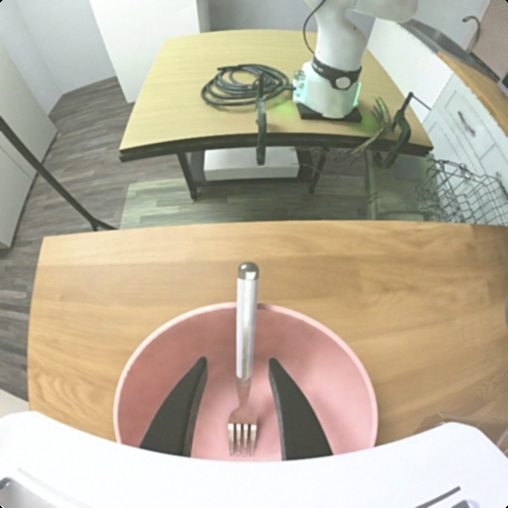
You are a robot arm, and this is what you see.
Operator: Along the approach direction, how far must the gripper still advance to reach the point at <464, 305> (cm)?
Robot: 8.6 centimetres
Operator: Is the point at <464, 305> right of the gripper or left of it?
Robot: Right
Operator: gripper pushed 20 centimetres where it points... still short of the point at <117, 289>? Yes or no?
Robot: No
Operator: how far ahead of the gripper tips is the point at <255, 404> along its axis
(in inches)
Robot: 1.6 inches
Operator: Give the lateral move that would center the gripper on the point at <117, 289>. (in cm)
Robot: Left: 15.0 centimetres
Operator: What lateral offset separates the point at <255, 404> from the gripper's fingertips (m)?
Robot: Right: 0.013 metres
